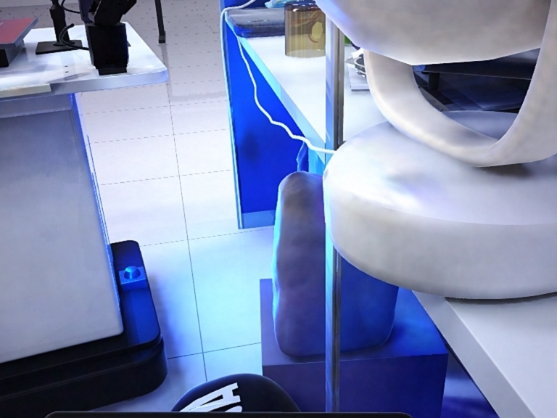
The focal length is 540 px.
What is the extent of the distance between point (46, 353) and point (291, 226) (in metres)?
0.71

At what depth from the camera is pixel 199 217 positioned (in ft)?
6.69

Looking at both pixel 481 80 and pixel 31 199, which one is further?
pixel 31 199

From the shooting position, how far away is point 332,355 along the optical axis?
25.10 inches

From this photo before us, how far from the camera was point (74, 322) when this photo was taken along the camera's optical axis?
1.15 metres

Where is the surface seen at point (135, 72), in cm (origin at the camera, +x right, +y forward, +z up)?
(-22.8, 86.1, 21.6)

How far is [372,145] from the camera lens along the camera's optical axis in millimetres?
398

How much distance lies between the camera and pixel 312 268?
791 mm

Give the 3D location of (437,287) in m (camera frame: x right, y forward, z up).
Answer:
(0.088, 0.299, -0.043)

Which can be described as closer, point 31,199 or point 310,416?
point 310,416

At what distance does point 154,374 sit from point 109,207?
3.596 feet

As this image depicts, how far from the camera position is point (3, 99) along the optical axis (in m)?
0.81

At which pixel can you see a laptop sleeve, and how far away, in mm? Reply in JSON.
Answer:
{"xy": [265, 18], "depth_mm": 1200}

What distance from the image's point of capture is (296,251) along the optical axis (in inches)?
30.86

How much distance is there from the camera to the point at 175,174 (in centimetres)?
242.6

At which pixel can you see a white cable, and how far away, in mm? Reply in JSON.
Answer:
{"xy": [296, 136], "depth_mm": 671}

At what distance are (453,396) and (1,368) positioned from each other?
3.193 feet

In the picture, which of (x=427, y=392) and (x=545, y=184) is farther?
(x=427, y=392)

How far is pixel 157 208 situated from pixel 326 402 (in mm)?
1537
